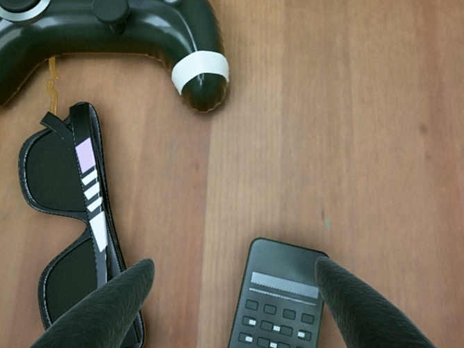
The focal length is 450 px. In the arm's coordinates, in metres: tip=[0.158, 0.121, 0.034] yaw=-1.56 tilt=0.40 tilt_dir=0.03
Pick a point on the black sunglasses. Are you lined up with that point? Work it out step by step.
Black sunglasses: at (62, 164)
Spot straight below the gripper: (235, 271)
Offset right in the picture ≈ -0.103 m
Offset up in the picture ≈ 0.062 m
Picture right, in the arm's axes = (cos(yaw), sin(yaw)) = (cos(-1.56), sin(-1.56)) = (0.011, -1.000)
Picture up, in the arm's axes = (-sin(yaw), cos(yaw)) = (1.000, 0.011)
Move = offset right · picture right + offset up · picture up = -0.103 · (0.011, -1.000) + 0.062 · (1.000, 0.011) = (0.061, 0.104) m
New position = tip + move = (0.158, 0.121) + (0.061, 0.104) = (0.219, 0.225) m
Length of the move = √(0.061² + 0.104²) = 0.121 m
Lined up (within 0.02 m)? 0.121 ≥ 0.02, so no
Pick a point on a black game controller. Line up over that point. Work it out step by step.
Black game controller: at (33, 23)
Spot straight below the gripper: (235, 271)
Offset right in the picture ≈ -0.121 m
Offset up in the picture ≈ 0.142 m
Picture right, in the arm's axes = (cos(yaw), sin(yaw)) = (cos(-1.56), sin(-1.56)) = (0.011, -1.000)
Picture up, in the arm's axes = (-sin(yaw), cos(yaw)) = (1.000, 0.011)
Move = offset right · picture right + offset up · picture up = -0.121 · (0.011, -1.000) + 0.142 · (1.000, 0.011) = (0.141, 0.123) m
New position = tip + move = (0.158, 0.121) + (0.141, 0.123) = (0.299, 0.244) m
Length of the move = √(0.141² + 0.123²) = 0.187 m
Lined up before the move (within 0.02 m)? 0.187 ≥ 0.02, so no
